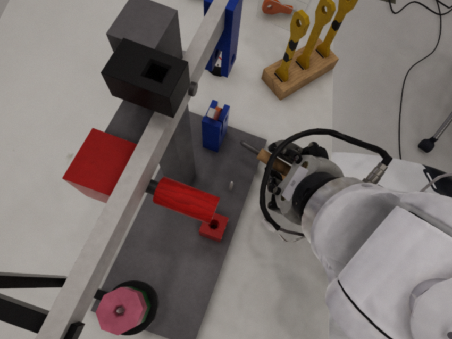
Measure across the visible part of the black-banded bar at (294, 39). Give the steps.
Real size ≈ 11.5 cm
Opposite edges: (282, 80), (304, 11)
Size in the image = √((304 − 282)² + (80 − 11)²) = 72 px
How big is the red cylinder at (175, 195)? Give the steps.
Real size ≈ 5.2 cm
Opposite edges: (148, 185), (215, 211)
Size in the image = √((215 − 148)² + (211 − 185)²) = 72 px
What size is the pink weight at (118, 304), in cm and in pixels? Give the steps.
Real size ≈ 4.0 cm
Opposite edges: (112, 290), (130, 329)
Size in the image = √((130 − 112)² + (329 − 290)²) = 43 px
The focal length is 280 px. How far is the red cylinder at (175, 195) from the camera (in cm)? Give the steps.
Depth = focal length × real size / size in the image = 280 × 5.2 / 72 = 20.2 cm
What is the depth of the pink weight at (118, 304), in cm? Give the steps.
Depth = focal length × real size / size in the image = 280 × 4.0 / 43 = 26.0 cm
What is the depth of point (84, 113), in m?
0.45
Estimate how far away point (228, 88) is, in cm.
49.1
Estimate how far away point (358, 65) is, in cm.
144.2
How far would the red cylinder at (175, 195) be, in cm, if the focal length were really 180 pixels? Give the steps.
Depth = focal length × real size / size in the image = 180 × 5.2 / 72 = 13.0 cm
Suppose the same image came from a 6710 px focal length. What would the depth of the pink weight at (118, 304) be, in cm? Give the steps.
Depth = focal length × real size / size in the image = 6710 × 4.0 / 43 = 624.2 cm
